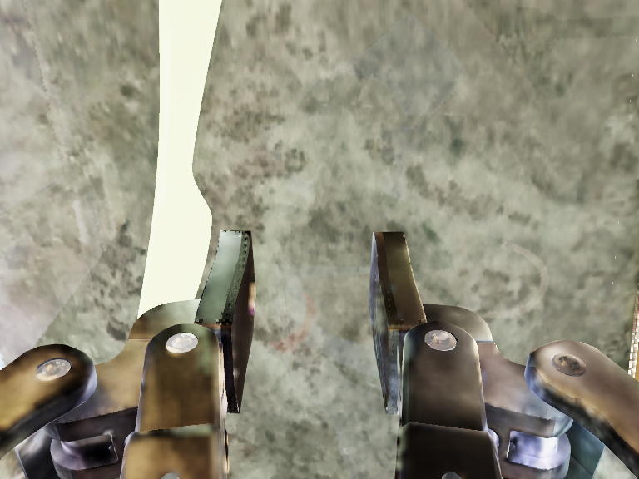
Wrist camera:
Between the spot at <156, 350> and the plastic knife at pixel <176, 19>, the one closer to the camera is the spot at <156, 350>.
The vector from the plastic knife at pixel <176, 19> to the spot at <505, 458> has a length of 0.148 m.
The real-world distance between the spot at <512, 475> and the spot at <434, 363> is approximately 0.025 m.
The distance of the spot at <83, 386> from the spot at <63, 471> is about 0.017 m.
